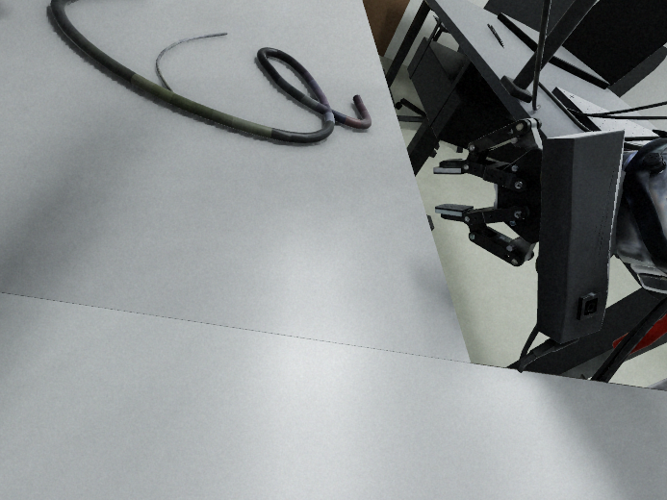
Q1. From the laptop computer at [614, 52], how far is the spot at pixel [605, 435]? In inches, please.
A1. 47.9 in

Q2. Depth reading at the spot at pixel [353, 71]? In inches, please.
A2. 18.0 in

Q3. Tell me whether the spot at pixel [150, 118] is closer to the camera than the laptop computer at [614, 52]. Answer yes or no.
A3. yes

Q4. camera to the spot at pixel [97, 317] distance pls
In inches, please.
A4. 6.3 in

